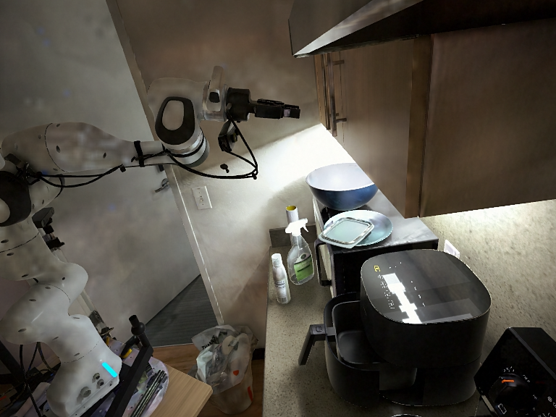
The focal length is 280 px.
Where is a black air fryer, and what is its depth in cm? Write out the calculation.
Position in the image: (410, 300)
Edge pixels: (323, 314), (483, 343)
Apparent size = √((483 − 323)² + (343 − 314)²) = 163 px
Real size ≈ 40.9 cm
Depth = focal length × real size / apparent size = 280 × 40.9 / 163 = 70.3 cm
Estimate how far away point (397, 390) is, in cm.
74.4
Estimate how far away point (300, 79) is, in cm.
111.9
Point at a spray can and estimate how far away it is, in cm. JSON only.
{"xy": [280, 275], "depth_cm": 103.5}
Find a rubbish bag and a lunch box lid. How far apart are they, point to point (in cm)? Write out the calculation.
Rubbish bag: at (226, 363), depth ≈ 141.8 cm
Lunch box lid: at (336, 234), depth ≈ 92.8 cm
Difference in the image plane ≈ 82.1 cm
Depth difference = 141.8 − 92.8 = 49.0 cm
Distance = √(difference in the image plane² + depth difference²) = √(82.1² + 49.0²) = 95.6 cm
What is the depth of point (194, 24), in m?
1.036
